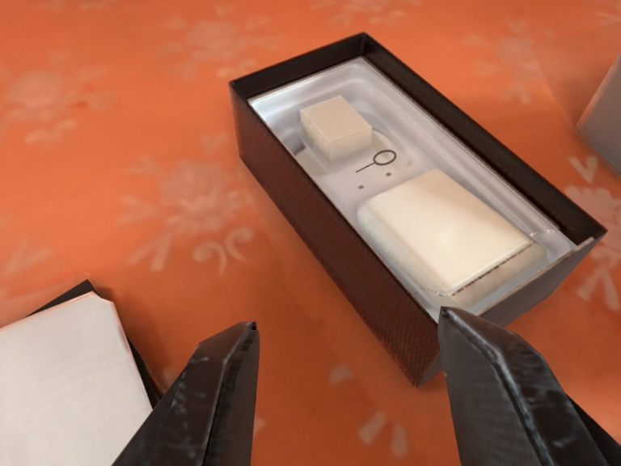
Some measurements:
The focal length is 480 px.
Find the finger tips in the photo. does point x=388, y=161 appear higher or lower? Higher.
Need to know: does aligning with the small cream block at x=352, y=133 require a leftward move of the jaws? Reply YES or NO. NO.
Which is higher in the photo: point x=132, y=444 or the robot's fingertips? The robot's fingertips.
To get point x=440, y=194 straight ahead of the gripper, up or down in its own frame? Down.
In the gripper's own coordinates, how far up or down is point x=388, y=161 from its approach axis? Down by 19 millimetres.
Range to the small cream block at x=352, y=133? 266 millimetres.
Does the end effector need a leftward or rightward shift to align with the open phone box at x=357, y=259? Right.
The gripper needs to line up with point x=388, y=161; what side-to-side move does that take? Right by 36 millimetres.
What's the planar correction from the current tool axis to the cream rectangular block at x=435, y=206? Right by 53 millimetres / down by 27 millimetres.
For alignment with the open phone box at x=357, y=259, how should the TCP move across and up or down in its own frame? Right by 13 millimetres / down by 42 millimetres.
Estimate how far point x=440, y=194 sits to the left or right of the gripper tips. Right by 57 millimetres.
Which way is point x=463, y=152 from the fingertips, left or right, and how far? Right by 75 millimetres.
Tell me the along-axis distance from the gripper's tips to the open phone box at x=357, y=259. 107 millimetres.
